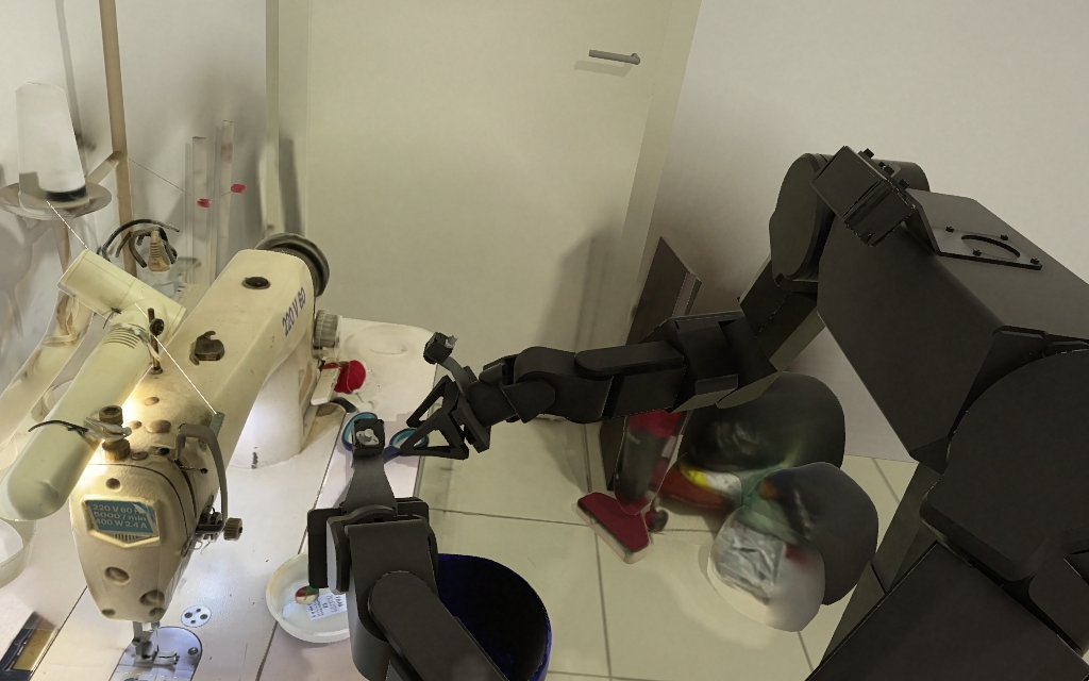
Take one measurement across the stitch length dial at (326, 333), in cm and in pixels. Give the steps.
True span ≈ 5.0 cm
Opposite edges: (323, 356), (329, 314)
Span in pixels = √((329 − 323)² + (356 − 314)²) = 42 px
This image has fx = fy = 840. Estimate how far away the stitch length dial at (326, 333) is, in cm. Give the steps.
Depth = focal length × true span ÷ span in pixels = 840 × 5.0 ÷ 42 = 100.0 cm
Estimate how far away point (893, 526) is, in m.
0.803
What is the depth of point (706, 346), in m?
1.054
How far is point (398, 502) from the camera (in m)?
0.726
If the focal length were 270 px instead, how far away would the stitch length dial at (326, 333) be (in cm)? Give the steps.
Depth = focal length × true span ÷ span in pixels = 270 × 5.0 ÷ 42 = 32.1 cm
